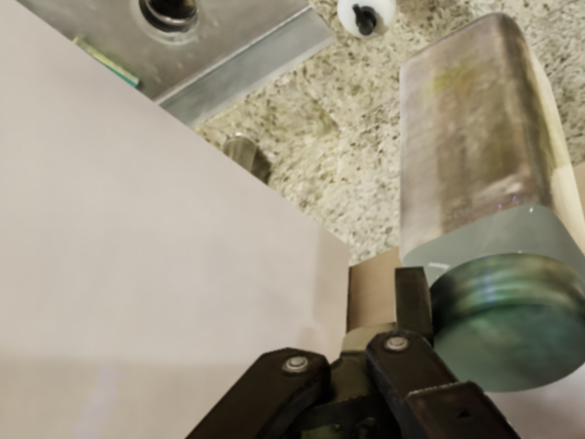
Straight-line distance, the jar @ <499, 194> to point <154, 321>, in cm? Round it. 14 cm.
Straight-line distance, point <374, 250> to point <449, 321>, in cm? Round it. 65 cm.
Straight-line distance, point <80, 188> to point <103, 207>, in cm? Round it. 1 cm.
